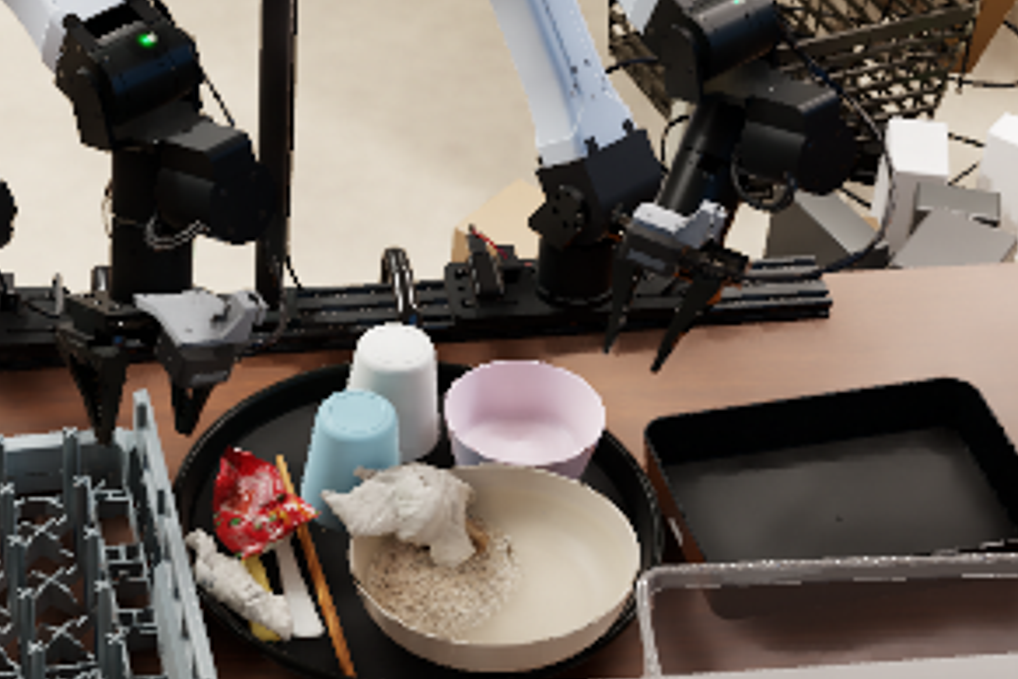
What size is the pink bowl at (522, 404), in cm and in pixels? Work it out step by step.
Physical size: about 12.1 cm
Opposite edges: (444, 406), (604, 426)
Apparent size = sqrt((604 - 444)^2 + (426 - 406)^2) = 161 px
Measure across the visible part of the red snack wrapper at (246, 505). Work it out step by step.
Physical size: about 6.3 cm
Opposite edges: (217, 534), (279, 476)
Apparent size = sqrt((279 - 217)^2 + (534 - 476)^2) = 85 px
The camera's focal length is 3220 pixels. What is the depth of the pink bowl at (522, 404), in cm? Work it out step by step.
Depth = focal length * physical size / apparent size = 3220 * 12.1 / 161 = 242.0 cm
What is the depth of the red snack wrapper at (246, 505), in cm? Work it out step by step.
Depth = focal length * physical size / apparent size = 3220 * 6.3 / 85 = 238.7 cm
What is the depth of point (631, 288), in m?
2.308
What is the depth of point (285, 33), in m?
2.360
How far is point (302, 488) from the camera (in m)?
2.390
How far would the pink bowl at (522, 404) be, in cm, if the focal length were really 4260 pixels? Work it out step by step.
Depth = focal length * physical size / apparent size = 4260 * 12.1 / 161 = 320.2 cm
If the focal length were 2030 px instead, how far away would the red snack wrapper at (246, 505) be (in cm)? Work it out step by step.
Depth = focal length * physical size / apparent size = 2030 * 6.3 / 85 = 150.5 cm
